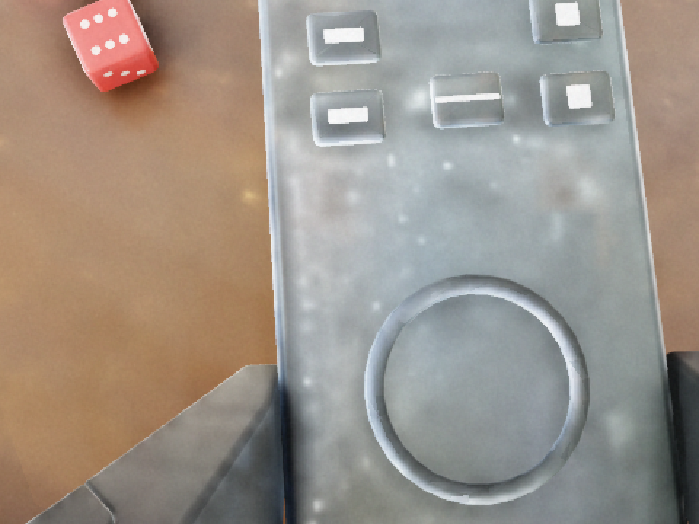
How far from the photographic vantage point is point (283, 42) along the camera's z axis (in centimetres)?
10.2

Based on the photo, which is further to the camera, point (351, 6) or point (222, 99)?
point (222, 99)

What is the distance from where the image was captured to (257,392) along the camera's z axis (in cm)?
9.5

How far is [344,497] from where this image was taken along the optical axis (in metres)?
0.097

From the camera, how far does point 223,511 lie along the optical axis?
0.246 feet

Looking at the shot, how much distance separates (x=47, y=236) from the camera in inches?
7.85

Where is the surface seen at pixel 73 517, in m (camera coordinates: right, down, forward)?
(-0.020, 0.018, 0.067)

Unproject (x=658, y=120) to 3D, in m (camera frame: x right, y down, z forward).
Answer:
(0.068, -0.031, 0.206)

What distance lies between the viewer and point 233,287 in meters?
0.199

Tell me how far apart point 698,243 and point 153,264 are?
4.64 inches

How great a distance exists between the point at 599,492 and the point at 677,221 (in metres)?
0.120

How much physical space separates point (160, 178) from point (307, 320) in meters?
0.112

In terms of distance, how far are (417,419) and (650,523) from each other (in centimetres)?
2.7

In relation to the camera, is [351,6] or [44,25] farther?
[44,25]

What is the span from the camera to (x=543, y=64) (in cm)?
10.4

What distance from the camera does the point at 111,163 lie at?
0.201m

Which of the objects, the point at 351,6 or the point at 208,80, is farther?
the point at 208,80
